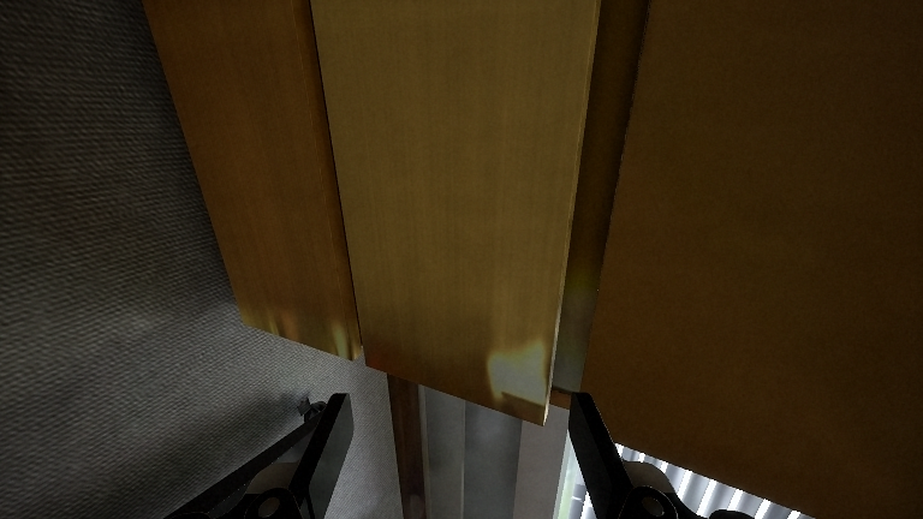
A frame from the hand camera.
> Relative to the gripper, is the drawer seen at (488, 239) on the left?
nope
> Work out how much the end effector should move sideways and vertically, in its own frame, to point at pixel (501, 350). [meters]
0.034 meters to the right and 0.076 meters down
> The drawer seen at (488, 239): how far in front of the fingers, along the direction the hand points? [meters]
0.127 meters
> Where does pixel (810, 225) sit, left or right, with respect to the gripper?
right
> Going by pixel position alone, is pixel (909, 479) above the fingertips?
nope
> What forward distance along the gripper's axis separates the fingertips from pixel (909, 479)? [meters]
0.014 meters
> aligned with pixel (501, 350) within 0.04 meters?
nope
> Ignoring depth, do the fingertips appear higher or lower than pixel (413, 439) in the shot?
higher
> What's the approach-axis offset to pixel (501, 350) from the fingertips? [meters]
0.123 meters
